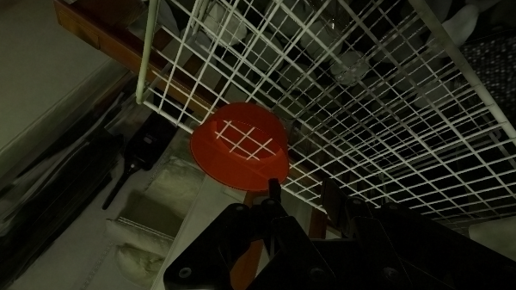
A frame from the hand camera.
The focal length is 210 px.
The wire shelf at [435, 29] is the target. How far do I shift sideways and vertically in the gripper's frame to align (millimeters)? Right: 92 millimeters; up: 115 millimeters.
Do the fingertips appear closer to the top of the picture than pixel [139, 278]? Yes.
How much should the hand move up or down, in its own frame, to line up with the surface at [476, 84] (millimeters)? Up: 79 millimeters.
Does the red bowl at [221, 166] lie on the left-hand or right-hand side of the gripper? Left.
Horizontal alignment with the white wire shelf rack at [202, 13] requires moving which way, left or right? Left.
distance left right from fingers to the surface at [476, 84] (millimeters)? Right: 143 millimeters.
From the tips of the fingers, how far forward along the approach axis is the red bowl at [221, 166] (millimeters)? About 120 millimeters.
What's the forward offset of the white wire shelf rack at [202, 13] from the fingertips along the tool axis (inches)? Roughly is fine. About 9 inches.
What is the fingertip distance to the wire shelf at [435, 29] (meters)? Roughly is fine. About 0.15 meters.
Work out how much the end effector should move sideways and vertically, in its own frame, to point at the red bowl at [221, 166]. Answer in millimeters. Left: 85 millimeters; down: 25 millimeters.
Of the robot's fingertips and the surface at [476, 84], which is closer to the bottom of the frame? The robot's fingertips.
